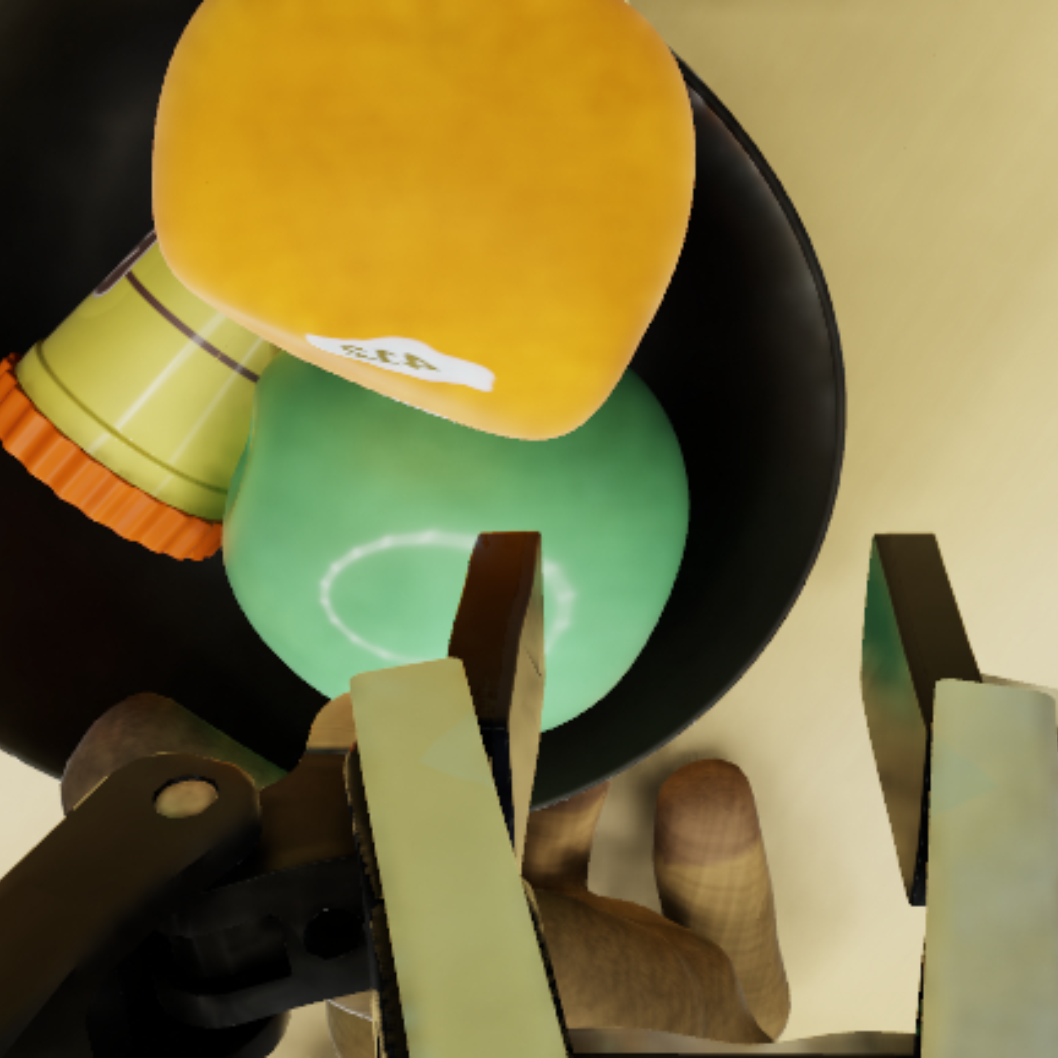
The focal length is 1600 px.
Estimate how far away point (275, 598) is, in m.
0.254
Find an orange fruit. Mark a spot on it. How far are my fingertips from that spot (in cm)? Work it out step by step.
Where the fingertips would meet: at (704, 599), depth ≈ 18.3 cm
Orange fruit: at (468, 177), depth ≈ 18.0 cm
Forward = object depth - fingertip depth = 18.0 - 18.3 = -0.3 cm
Right of the fingertips ≈ -2.7 cm
Down from the fingertips ≈ -4.8 cm
Straight-line distance = √(forward² + right² + down²) = √((-0.3)² + (-2.7)² + (-4.8)²) = 5.5 cm
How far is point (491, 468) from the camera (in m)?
0.250
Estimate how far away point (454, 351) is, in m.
0.190
